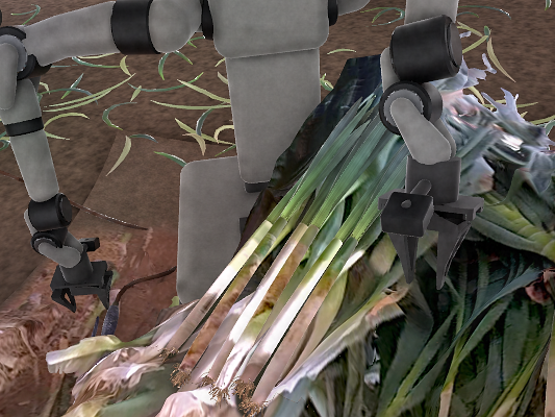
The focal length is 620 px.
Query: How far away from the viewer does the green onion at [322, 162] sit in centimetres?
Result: ~96.8 cm.
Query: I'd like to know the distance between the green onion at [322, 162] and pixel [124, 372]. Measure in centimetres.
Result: ~42.8 cm.
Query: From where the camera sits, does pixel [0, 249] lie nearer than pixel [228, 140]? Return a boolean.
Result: True
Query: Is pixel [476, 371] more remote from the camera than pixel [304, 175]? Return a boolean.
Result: False
